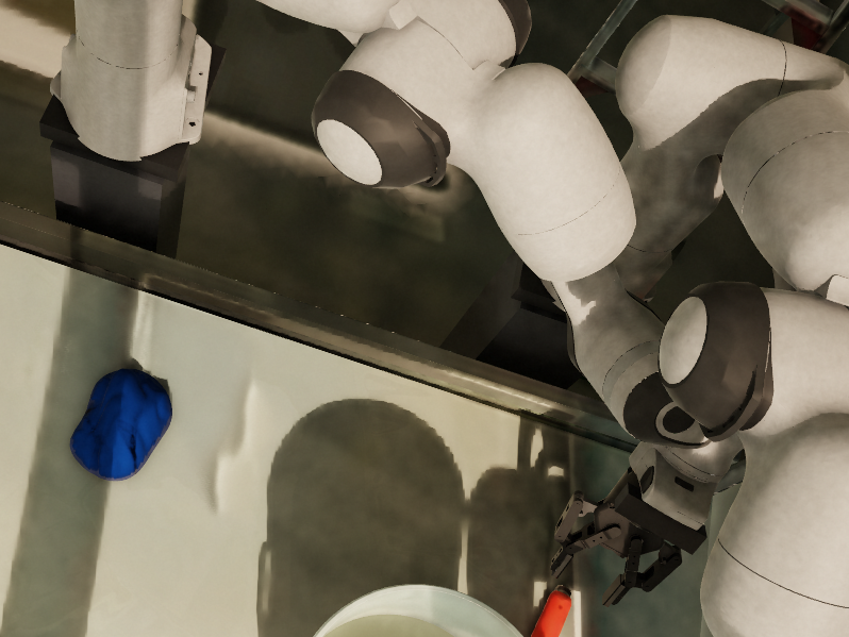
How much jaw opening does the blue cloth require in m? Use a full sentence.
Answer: The true width of the blue cloth is 0.095 m.
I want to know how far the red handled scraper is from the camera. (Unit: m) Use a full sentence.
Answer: Looking through the camera, the red handled scraper is about 1.123 m away.
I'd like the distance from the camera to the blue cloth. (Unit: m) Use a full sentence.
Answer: The camera is separated from the blue cloth by 1.074 m.
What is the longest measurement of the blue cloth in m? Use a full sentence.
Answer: Lengthwise, the blue cloth comes in at around 0.142 m.
